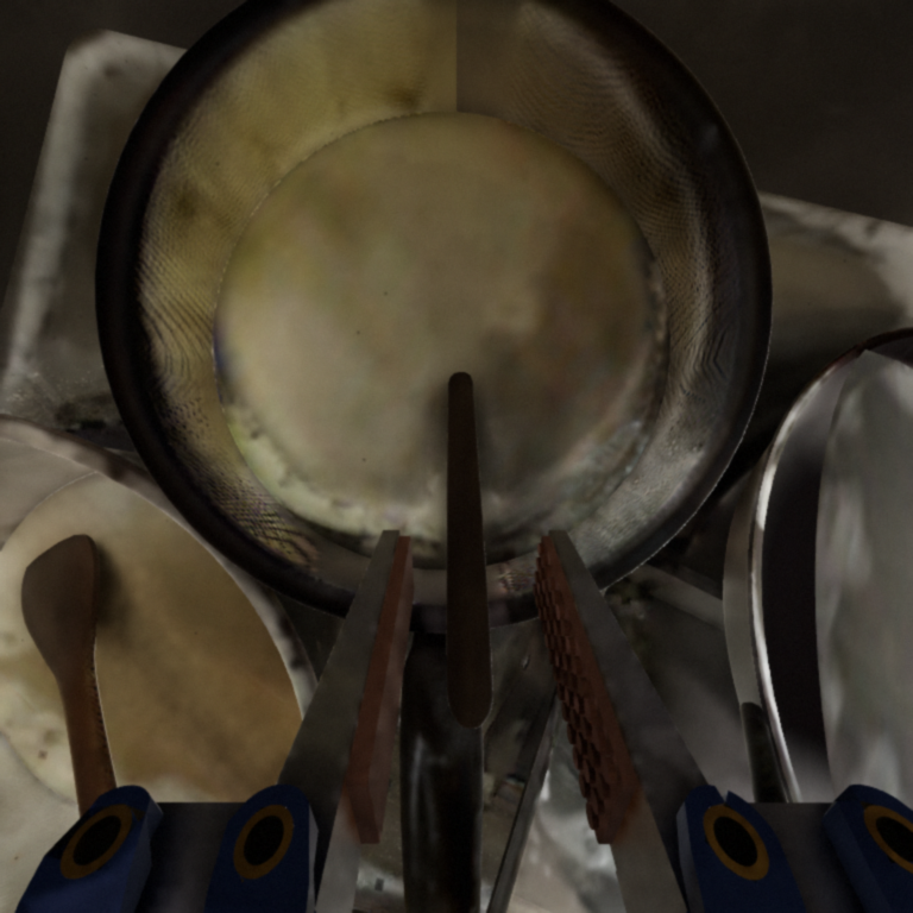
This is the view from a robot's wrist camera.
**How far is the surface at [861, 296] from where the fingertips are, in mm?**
Around 320 mm

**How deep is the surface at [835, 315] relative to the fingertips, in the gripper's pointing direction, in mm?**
Around 177 mm

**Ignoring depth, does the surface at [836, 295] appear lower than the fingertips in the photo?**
No

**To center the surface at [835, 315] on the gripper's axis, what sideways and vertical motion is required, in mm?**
240 mm right, 48 mm up

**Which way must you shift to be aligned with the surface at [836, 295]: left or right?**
Right

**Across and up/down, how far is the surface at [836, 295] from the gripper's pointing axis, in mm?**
241 mm right, 59 mm up

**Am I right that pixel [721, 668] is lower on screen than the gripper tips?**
Yes

